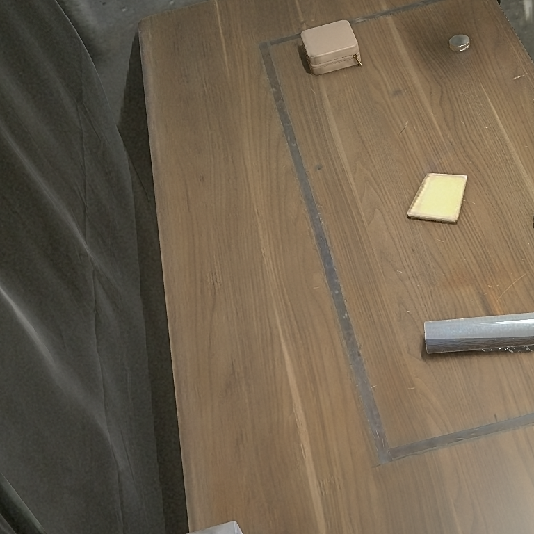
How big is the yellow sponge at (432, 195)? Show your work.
Real size ≈ 7.8 cm
Endpoints: (416, 193), (462, 199)
Apparent size = √((462 − 416)² + (199 − 193)²) = 46 px
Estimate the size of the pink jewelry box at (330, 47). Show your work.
Real size ≈ 10.4 cm
Endpoints: (305, 54), (357, 41)
Apparent size = √((357 − 305)² + (54 − 41)²) = 54 px
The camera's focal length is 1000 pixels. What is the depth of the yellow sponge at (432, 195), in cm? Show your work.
Distance from the camera = focal length × real size ÷ apparent size = 1000 × 7.8 ÷ 46 = 169.6 cm
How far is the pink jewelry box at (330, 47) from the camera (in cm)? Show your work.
Distance from the camera = focal length × real size ÷ apparent size = 1000 × 10.4 ÷ 54 = 192.6 cm
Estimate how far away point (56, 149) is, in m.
1.652
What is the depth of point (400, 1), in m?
2.081
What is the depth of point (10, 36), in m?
1.655
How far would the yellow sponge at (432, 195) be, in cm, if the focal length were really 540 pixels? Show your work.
Distance from the camera = focal length × real size ÷ apparent size = 540 × 7.8 ÷ 46 = 91.6 cm
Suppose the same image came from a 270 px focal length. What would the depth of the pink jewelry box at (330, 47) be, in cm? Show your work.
Distance from the camera = focal length × real size ÷ apparent size = 270 × 10.4 ÷ 54 = 52.0 cm
